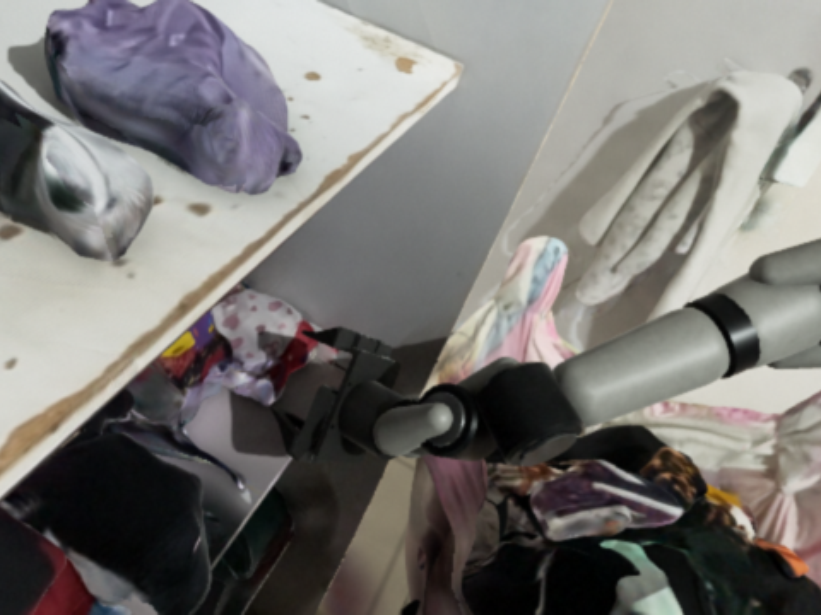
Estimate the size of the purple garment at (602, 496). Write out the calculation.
Physical size ≈ 18.7 cm
Edge pixels: (534, 510), (657, 486)
Size in pixels = √((657 − 534)² + (510 − 486)²) = 125 px
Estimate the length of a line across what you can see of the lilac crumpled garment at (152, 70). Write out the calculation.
Physical size ≈ 12.8 cm
Edge pixels: (48, 23), (288, 133)
Size in pixels = √((288 − 48)² + (133 − 23)²) = 264 px
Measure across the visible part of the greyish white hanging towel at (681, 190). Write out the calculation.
Physical size ≈ 51.4 cm
Edge pixels: (608, 300), (759, 73)
Size in pixels = √((759 − 608)² + (300 − 73)²) = 273 px
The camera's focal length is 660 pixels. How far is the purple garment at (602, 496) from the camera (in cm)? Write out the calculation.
Distance from the camera = focal length × physical size / size in pixels = 660 × 18.7 / 125 = 98.7 cm
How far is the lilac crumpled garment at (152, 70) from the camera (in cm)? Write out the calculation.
Distance from the camera = focal length × physical size / size in pixels = 660 × 12.8 / 264 = 32.0 cm
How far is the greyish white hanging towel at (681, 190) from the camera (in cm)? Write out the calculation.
Distance from the camera = focal length × physical size / size in pixels = 660 × 51.4 / 273 = 124.3 cm
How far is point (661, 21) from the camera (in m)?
1.31
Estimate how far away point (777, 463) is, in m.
1.03
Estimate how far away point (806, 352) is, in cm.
51.1
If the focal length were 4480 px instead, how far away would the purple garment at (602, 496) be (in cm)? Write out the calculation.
Distance from the camera = focal length × physical size / size in pixels = 4480 × 18.7 / 125 = 670.2 cm
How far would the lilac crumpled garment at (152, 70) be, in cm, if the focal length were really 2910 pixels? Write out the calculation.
Distance from the camera = focal length × physical size / size in pixels = 2910 × 12.8 / 264 = 141.1 cm
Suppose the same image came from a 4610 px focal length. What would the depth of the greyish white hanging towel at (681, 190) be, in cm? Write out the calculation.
Distance from the camera = focal length × physical size / size in pixels = 4610 × 51.4 / 273 = 868.0 cm
